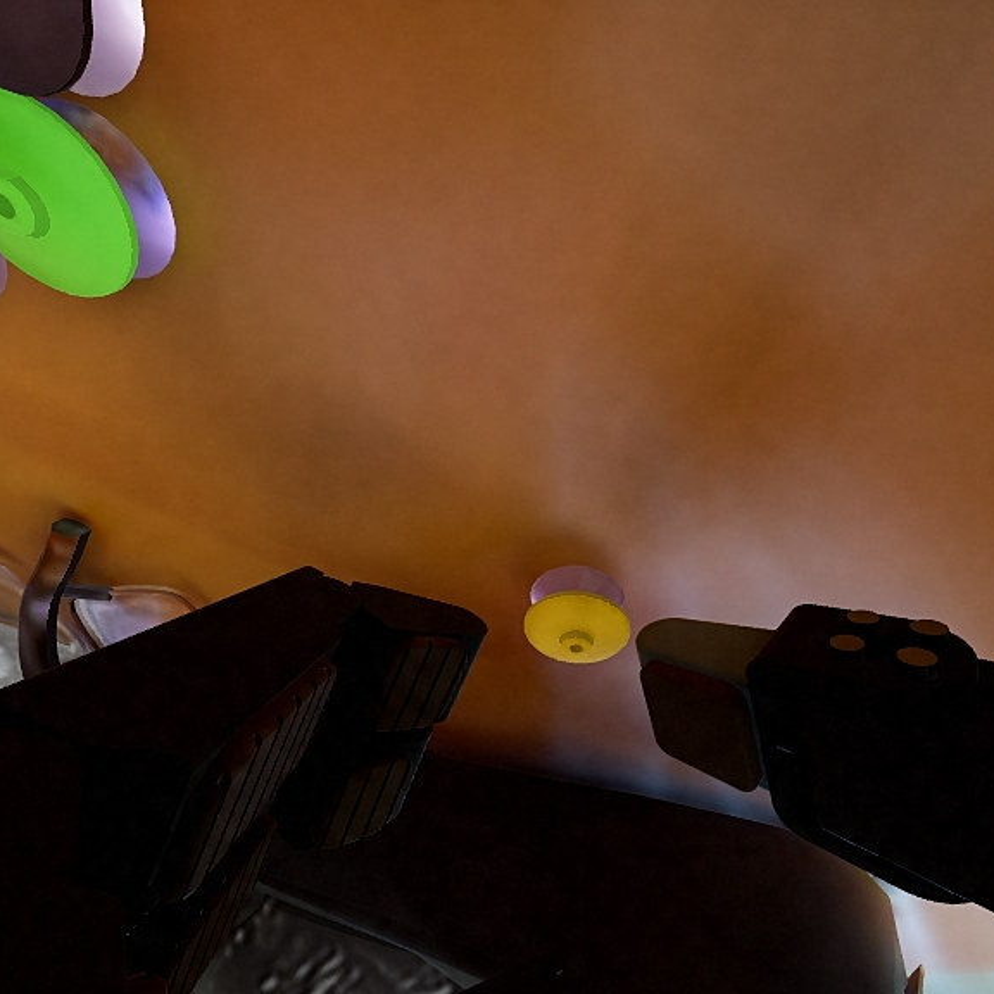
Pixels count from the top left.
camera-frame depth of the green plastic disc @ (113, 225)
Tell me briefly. Depth: 6.2 cm.
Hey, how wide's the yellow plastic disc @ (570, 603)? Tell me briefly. roughly 2.2 cm
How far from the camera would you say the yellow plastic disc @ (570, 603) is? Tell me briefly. Depth: 9.8 cm.
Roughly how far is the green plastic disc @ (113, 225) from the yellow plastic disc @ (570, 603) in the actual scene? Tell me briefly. ~9.7 cm
